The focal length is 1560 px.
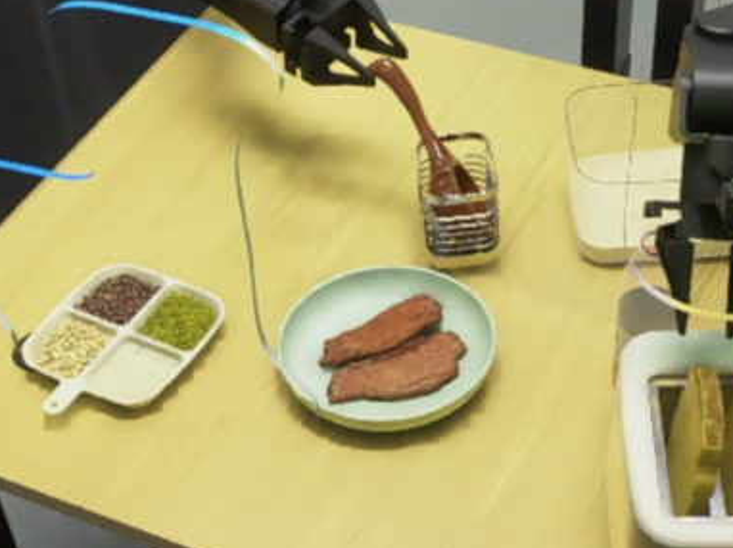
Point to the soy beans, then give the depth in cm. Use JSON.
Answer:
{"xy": [64, 351], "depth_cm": 152.6}

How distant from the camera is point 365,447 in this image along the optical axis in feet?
4.670

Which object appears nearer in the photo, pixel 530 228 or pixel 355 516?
pixel 355 516

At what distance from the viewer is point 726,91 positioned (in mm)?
1146

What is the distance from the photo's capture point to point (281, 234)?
164.8cm

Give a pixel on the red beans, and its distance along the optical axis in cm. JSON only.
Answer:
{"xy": [114, 307], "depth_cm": 155.8}

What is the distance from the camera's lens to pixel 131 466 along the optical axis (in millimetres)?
1425

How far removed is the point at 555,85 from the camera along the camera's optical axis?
5.939 ft

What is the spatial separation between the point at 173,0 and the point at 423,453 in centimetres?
161.5

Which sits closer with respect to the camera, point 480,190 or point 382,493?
point 382,493

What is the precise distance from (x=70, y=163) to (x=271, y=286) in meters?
0.318

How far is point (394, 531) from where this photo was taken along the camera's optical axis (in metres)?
1.350

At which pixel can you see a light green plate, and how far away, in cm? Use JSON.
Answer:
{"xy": [338, 313], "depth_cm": 154.3}

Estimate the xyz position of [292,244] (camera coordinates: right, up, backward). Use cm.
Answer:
(-7.7, 3.1, -163.6)

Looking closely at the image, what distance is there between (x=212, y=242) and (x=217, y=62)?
1.067 ft

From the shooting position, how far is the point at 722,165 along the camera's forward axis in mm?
1141

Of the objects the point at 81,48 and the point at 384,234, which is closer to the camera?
the point at 384,234

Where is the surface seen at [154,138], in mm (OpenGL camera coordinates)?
(-240, 153, -1782)

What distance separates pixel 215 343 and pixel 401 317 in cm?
18.5

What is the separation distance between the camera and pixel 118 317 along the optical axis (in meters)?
1.548

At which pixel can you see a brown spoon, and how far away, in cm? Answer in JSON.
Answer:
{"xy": [453, 173], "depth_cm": 155.5}
